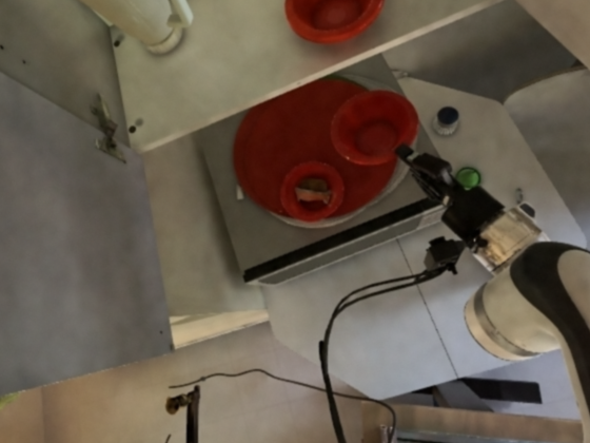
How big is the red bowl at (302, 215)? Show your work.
Real span ≈ 14.8 cm
Edge pixels: (283, 205), (340, 176)
Apparent span = √((340 − 283)² + (205 − 176)²) = 64 px
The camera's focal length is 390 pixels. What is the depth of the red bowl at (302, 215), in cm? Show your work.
Distance = focal length × real span / apparent span = 390 × 14.8 / 64 = 90.2 cm
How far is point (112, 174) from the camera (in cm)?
59.9
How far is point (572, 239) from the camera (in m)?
1.053
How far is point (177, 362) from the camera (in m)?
2.018
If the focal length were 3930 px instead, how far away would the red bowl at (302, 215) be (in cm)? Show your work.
Distance = focal length × real span / apparent span = 3930 × 14.8 / 64 = 908.8 cm
